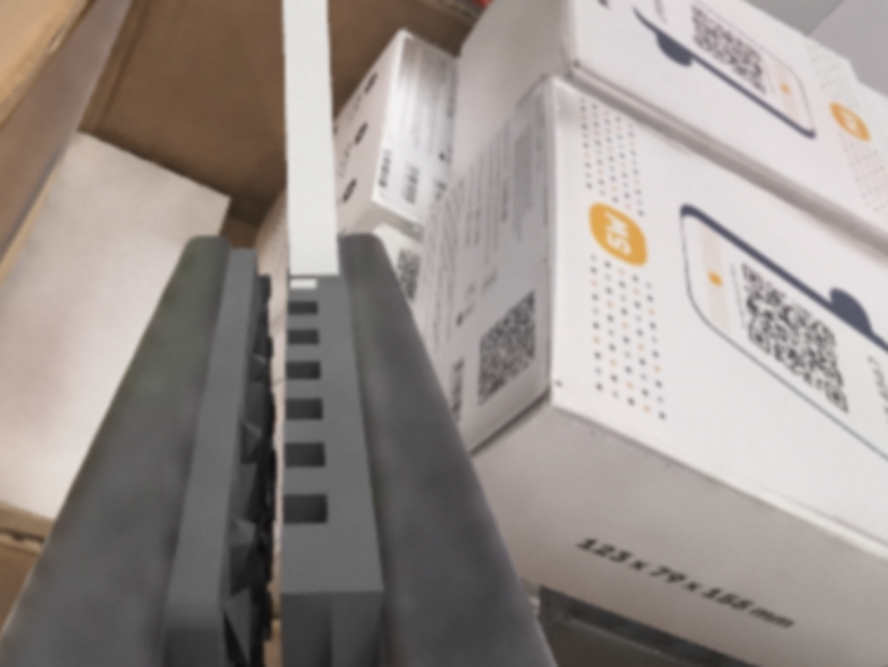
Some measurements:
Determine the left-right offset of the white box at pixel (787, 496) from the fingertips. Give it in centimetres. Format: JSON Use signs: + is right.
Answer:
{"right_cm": 11.6}
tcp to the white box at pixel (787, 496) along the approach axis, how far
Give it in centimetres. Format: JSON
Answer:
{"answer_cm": 10.1}
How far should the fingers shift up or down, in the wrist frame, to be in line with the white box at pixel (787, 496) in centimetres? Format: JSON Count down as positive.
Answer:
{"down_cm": 9.5}
